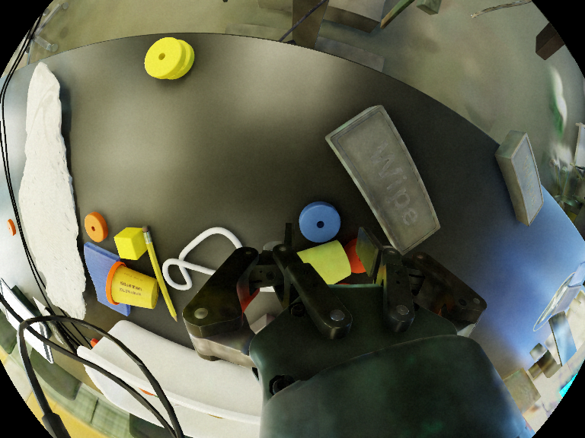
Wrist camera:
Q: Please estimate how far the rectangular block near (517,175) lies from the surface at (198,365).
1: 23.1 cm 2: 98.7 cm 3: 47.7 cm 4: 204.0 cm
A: 3
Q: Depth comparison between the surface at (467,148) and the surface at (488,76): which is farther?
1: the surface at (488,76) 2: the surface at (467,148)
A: 1
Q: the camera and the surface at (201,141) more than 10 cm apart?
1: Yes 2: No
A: 1
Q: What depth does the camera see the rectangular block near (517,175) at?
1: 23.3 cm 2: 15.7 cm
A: 2
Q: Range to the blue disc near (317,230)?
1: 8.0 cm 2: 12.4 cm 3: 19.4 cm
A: 3
